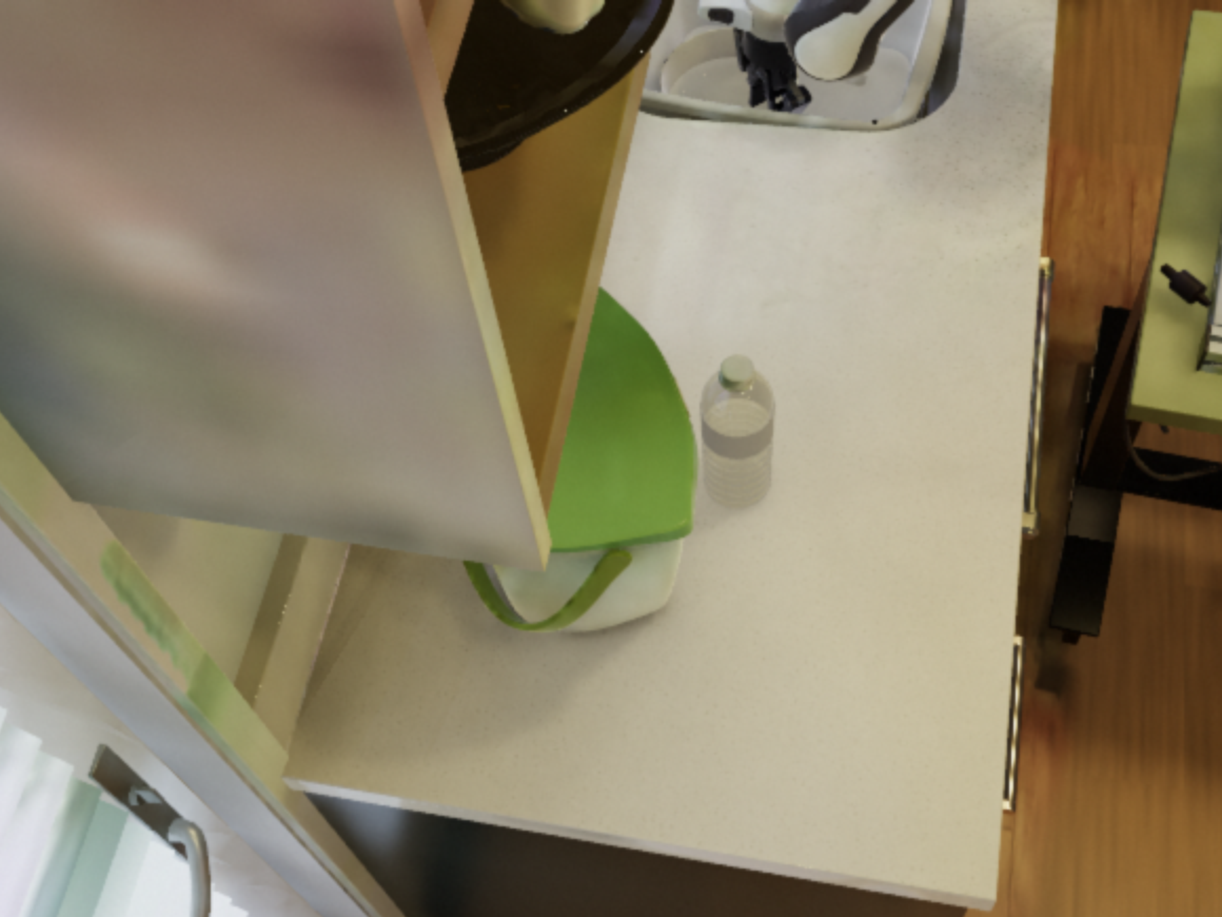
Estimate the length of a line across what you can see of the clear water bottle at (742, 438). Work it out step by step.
Physical size ≈ 6.3 cm
Edges: (701, 438), (772, 438)
Apparent size = 772 - 701 = 71 px
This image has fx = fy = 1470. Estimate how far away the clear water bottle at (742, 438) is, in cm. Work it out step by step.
Distance = focal length · physical size / apparent size = 1470 · 6.3 / 71 = 130.4 cm
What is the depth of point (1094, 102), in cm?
274.9
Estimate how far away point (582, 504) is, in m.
1.166
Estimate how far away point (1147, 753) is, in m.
2.149
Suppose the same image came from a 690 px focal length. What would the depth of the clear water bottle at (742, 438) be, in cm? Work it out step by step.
Distance = focal length · physical size / apparent size = 690 · 6.3 / 71 = 61.2 cm
